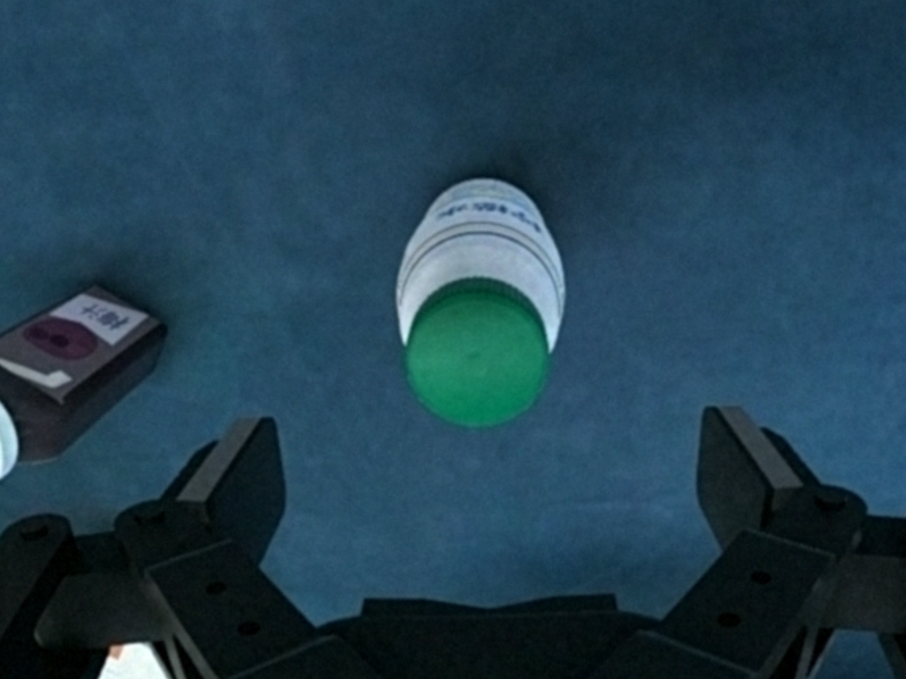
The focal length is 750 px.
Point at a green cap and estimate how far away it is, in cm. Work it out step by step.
Position in the image: (453, 365)
Edge pixels: (477, 276), (477, 425)
Apparent size = 425 - 276 = 149 px
Actual size ~ 4.3 cm
Distance = focal length * actual size / apparent size = 750 * 4.3 / 149 = 21.6 cm
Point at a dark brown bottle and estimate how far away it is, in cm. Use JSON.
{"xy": [53, 360], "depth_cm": 31.5}
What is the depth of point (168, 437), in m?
0.43
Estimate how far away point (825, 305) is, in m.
0.40
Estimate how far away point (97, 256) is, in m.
0.40
